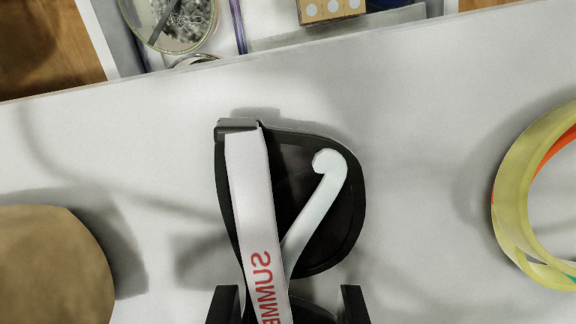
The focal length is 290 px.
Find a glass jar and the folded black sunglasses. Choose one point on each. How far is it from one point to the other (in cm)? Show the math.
Glass jar: at (134, 18), depth ≈ 25.9 cm
Folded black sunglasses: at (280, 194), depth ≈ 9.7 cm
Gap in the image plane ≈ 19.1 cm
Depth gap = 25.9 - 9.7 = 16.2 cm
Total distance = sqrt(gap in the image plane^2 + depth gap^2) = sqrt(19.1^2 + 16.2^2) = 25.0 cm
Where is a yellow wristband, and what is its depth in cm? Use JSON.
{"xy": [516, 189], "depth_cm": 8.6}
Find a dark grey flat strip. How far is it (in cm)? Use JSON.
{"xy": [152, 41], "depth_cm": 25.8}
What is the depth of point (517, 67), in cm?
8.9
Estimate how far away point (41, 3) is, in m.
0.735
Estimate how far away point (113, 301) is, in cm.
11.2
